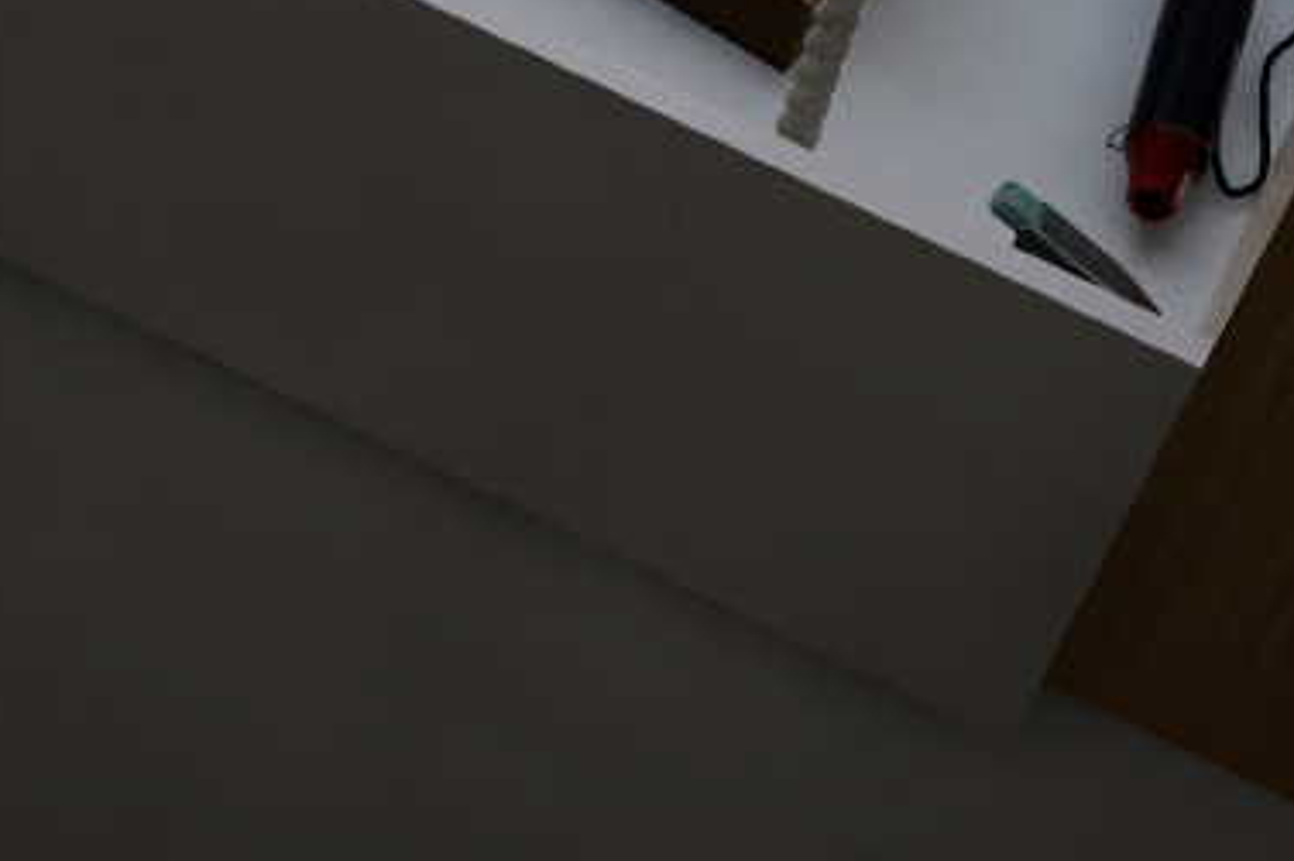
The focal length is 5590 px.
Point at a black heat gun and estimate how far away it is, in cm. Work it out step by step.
Location: (1179, 121)
Edge pixels: (1153, 29), (1239, 62)
Apparent span = √((1239 - 1153)² + (62 - 29)²) = 92 px
Actual span ≈ 4.5 cm
Distance from the camera = focal length · actual span / apparent span = 5590 · 4.5 / 92 = 273.4 cm
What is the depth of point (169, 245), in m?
2.612
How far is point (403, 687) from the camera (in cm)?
279.4
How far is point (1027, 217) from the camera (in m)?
2.446
